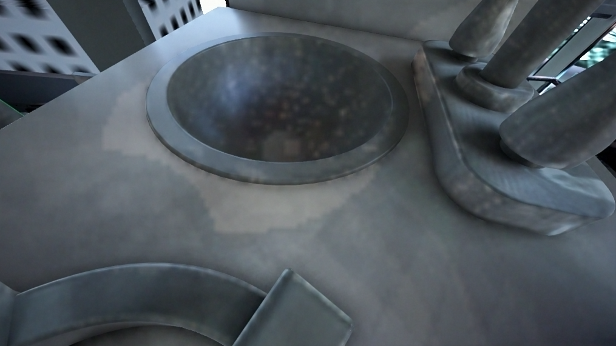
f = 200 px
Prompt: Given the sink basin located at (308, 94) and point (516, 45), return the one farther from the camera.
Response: the sink basin located at (308, 94)

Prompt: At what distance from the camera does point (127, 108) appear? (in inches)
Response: about 4.2 in

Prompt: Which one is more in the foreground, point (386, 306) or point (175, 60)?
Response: point (386, 306)

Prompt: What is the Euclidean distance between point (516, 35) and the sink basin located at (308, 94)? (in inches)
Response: about 5.7 in

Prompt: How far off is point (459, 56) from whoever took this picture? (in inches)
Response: about 5.6 in

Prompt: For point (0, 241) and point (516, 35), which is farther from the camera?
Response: point (516, 35)

